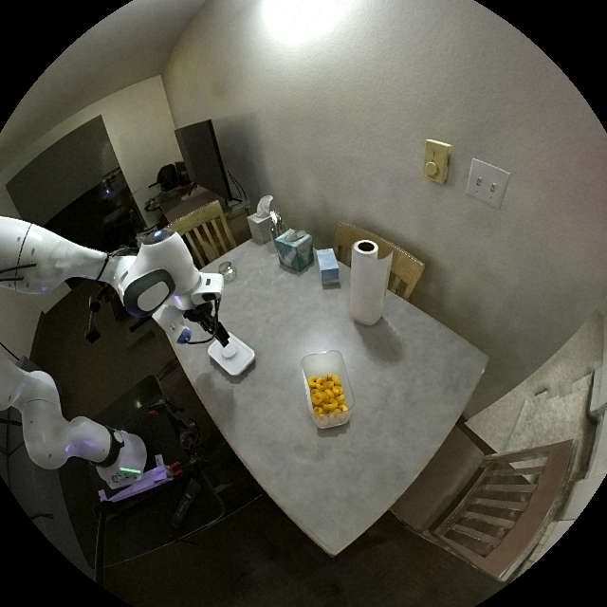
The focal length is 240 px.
From the camera's viewpoint, is pixel (273, 458) closer in than the white lid near (229, 355)? True or false? Answer: True.
What's the distance from my viewpoint to the white paper towel roll near (375, 282)? [m] Number only. Answer: 0.631
What depth does the camera see the light blue box near (328, 266) at? [m] Number only. Answer: 0.876
Pixel (386, 312): more than 1m from the lens or not? True or false? Answer: False.
Now find how far the chair near (213, 209) is from pixel (144, 491). [m] Number only. Answer: 1.493
